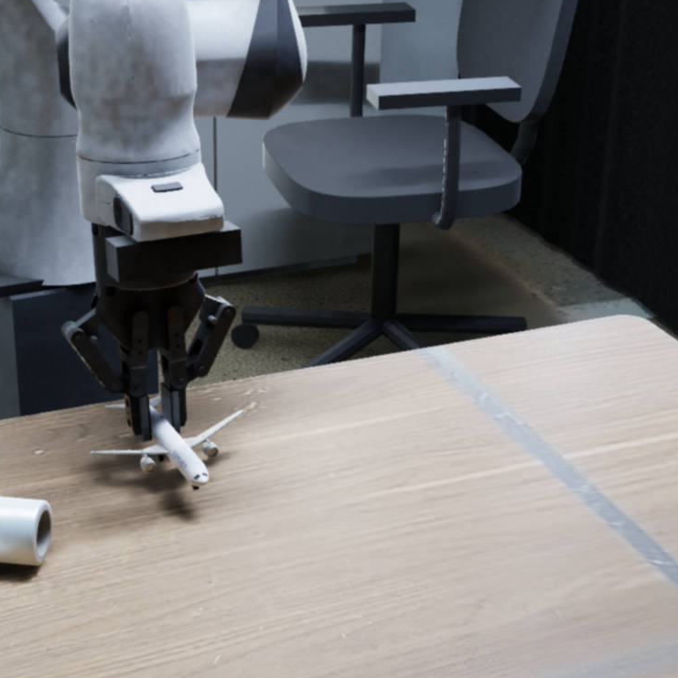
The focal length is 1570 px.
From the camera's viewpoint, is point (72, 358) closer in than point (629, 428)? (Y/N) N
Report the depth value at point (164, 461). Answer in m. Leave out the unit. 1.19
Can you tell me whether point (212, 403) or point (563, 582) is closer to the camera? point (563, 582)
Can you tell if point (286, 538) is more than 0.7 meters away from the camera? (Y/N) Y
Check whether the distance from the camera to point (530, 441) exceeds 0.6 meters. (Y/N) Y
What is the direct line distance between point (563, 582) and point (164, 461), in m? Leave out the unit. 0.32
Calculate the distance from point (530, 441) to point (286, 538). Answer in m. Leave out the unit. 0.24
